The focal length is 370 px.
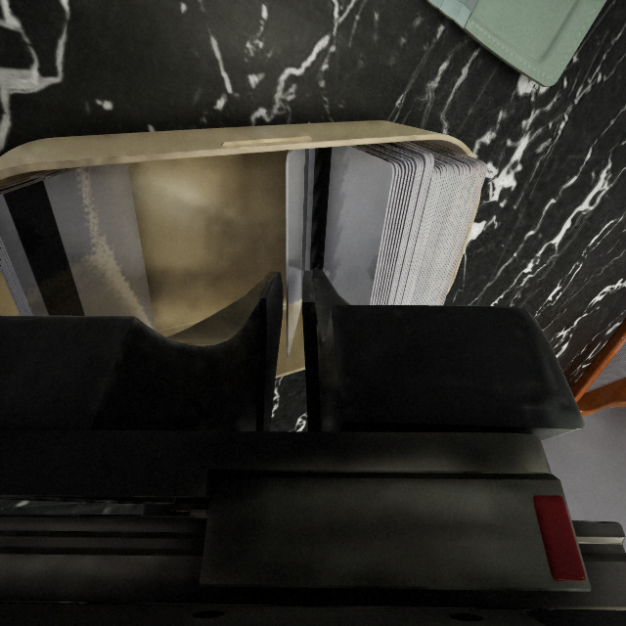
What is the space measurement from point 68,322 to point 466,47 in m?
0.198

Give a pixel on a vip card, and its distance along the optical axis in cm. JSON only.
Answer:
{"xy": [295, 215], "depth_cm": 13.7}

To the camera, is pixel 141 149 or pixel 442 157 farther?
pixel 442 157

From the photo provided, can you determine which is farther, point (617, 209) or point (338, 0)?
point (617, 209)

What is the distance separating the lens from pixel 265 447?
0.100 ft

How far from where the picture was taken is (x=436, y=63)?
163 millimetres

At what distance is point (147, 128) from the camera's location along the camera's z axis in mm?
132

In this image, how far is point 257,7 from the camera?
0.410 ft

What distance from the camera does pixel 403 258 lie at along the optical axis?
0.144m

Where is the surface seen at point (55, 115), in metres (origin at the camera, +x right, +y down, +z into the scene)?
(-0.084, -0.064, 0.119)

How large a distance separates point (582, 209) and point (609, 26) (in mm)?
121

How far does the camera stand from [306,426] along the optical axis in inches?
11.45

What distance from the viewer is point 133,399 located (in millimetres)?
39

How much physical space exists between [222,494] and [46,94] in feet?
0.466

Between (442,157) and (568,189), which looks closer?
(442,157)

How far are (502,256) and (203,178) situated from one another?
0.718ft

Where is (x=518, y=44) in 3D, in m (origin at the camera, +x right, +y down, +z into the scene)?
(0.093, -0.122, 0.167)

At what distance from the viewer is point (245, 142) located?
0.109m
